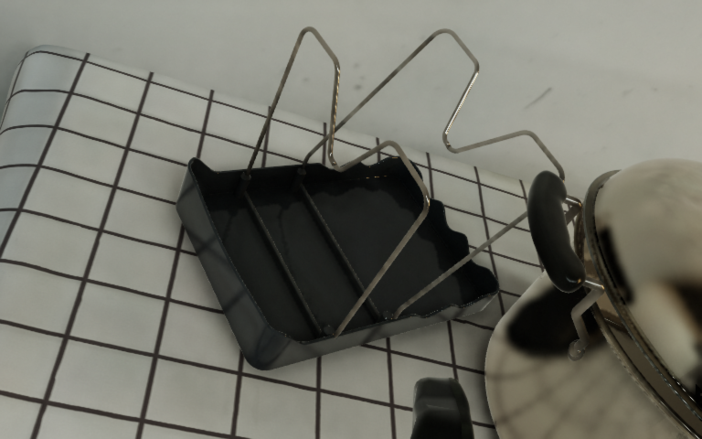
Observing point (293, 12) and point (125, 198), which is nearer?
point (125, 198)

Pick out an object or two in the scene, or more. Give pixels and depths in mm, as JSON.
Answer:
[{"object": "black rack", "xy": [305, 285], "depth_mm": 471}]

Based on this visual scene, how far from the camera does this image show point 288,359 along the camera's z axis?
1.376 ft

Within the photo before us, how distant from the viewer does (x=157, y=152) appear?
0.505 m

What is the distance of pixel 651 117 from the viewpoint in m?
0.614

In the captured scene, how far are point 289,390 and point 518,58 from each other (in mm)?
317

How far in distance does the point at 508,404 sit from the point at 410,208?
0.185 meters

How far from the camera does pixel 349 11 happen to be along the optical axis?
0.531m

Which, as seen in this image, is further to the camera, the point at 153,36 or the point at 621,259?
the point at 153,36

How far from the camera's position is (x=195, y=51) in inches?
21.65

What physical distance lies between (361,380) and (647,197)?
195mm

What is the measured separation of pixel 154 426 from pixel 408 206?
271 millimetres

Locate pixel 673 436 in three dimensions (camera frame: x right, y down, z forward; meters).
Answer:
(0.156, 0.105, 0.351)

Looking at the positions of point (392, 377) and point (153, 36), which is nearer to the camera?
point (392, 377)

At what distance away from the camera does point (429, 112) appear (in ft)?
1.969

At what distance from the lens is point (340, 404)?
16.65 inches

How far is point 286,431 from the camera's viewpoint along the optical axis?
39.7 cm

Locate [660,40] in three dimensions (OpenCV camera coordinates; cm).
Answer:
(23.9, -13.8, 56.0)
